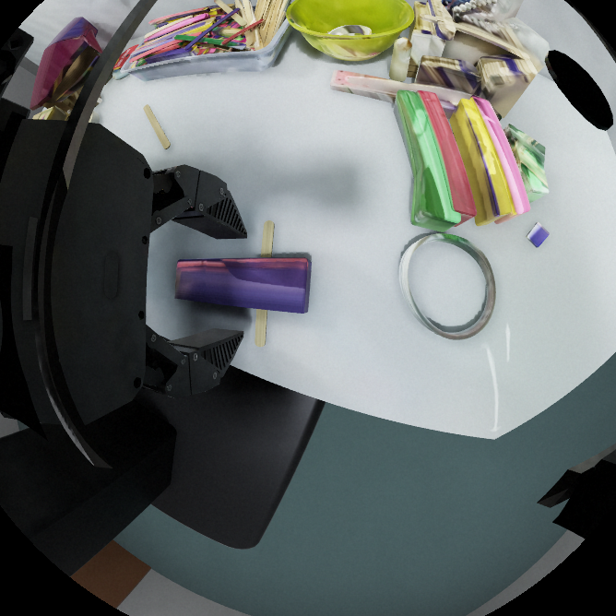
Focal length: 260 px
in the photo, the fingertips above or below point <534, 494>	above
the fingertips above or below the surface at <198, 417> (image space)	above
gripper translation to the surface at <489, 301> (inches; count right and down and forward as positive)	8.5, 0.6, 0.4
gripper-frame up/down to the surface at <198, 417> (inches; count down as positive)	8.5
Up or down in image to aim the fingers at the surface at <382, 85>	up
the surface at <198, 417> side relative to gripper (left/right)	left
